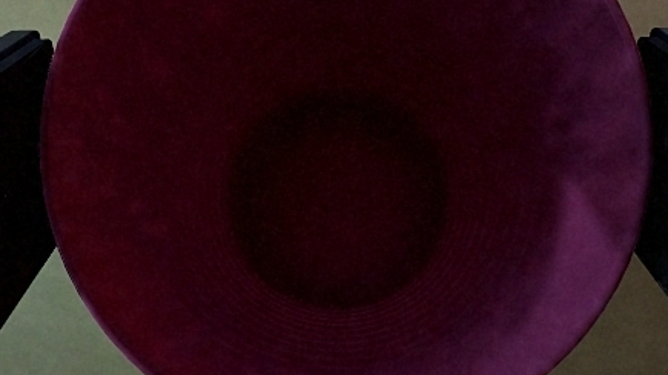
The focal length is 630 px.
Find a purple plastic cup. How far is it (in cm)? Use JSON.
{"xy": [378, 174], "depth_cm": 16.2}
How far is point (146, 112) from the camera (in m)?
0.10
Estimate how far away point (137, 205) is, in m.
0.10
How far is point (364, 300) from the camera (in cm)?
15.6
